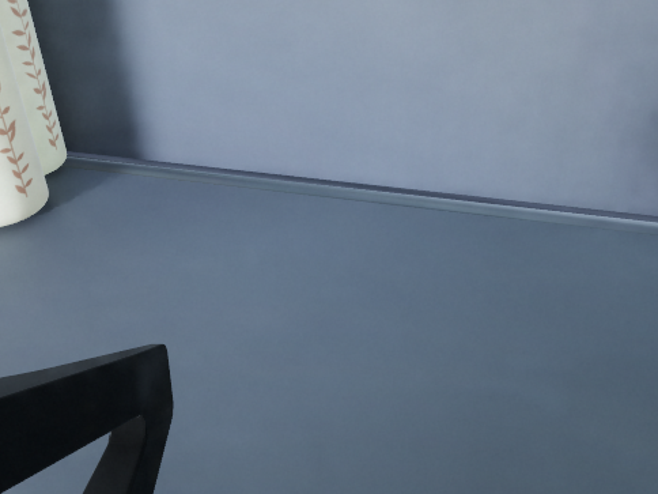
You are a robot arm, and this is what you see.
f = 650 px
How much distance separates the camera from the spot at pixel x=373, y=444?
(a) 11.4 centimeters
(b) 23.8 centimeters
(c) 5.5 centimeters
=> b
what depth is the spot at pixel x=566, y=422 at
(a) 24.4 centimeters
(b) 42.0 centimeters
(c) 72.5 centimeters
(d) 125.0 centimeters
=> a
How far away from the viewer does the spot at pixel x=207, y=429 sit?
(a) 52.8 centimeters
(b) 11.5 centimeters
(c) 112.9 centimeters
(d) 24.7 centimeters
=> d
